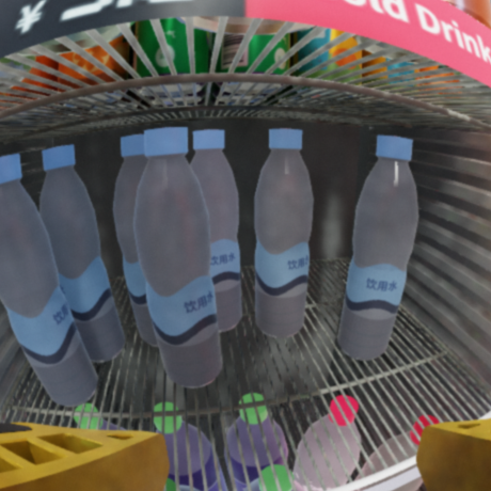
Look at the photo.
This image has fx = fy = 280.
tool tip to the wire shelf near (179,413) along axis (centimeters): 15
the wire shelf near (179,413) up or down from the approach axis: down
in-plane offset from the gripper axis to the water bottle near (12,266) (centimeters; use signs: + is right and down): -18, -5
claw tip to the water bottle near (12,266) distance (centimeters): 20
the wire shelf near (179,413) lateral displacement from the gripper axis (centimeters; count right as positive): -9
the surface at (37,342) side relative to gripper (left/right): left
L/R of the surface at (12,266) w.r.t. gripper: left
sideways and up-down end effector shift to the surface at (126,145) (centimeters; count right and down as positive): -13, -15
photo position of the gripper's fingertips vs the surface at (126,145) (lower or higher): lower
